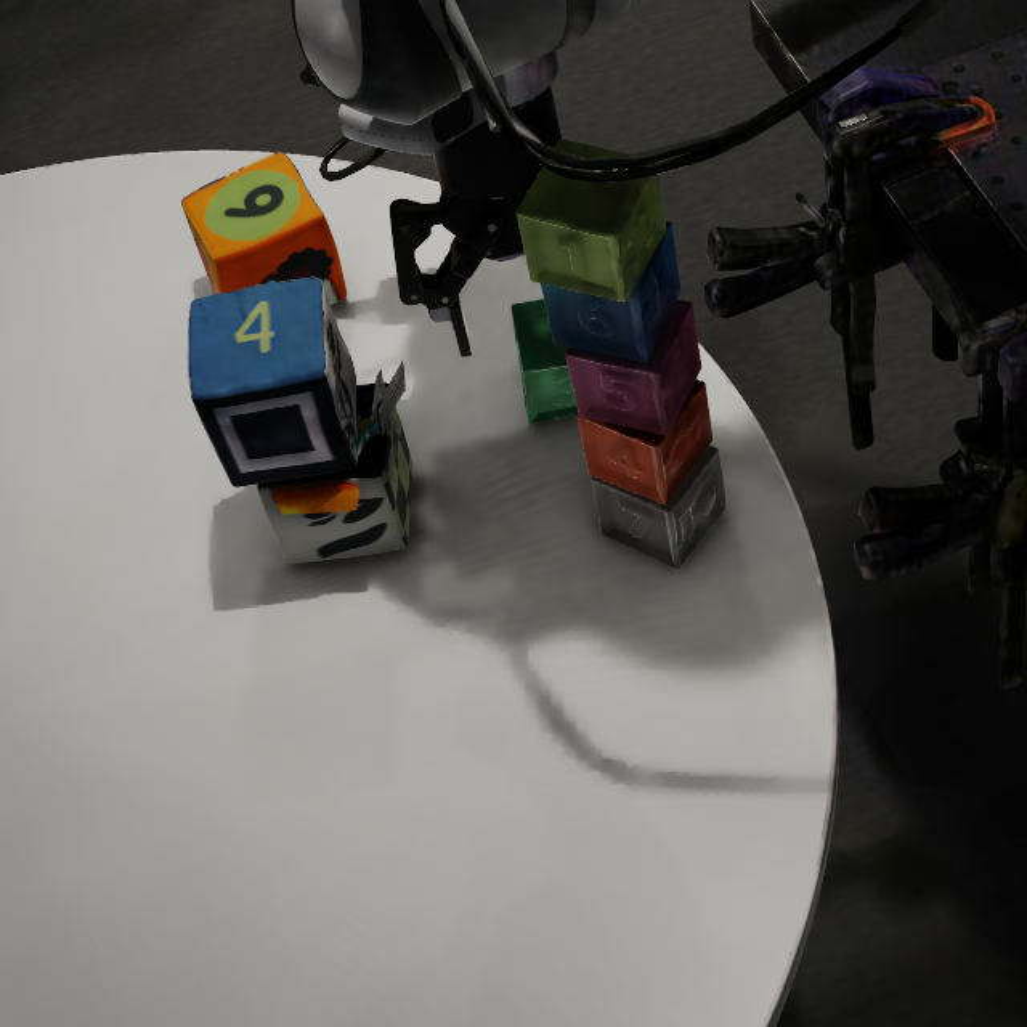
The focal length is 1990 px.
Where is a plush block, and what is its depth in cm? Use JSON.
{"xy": [291, 426], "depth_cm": 110.1}
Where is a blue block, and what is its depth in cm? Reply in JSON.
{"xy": [610, 331], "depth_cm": 102.9}
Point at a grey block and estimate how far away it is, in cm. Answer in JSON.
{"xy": [703, 482], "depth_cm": 114.2}
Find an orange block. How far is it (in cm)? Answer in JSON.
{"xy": [641, 451], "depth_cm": 109.0}
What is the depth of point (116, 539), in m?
1.238
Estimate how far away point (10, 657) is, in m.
1.193
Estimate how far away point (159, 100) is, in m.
2.750
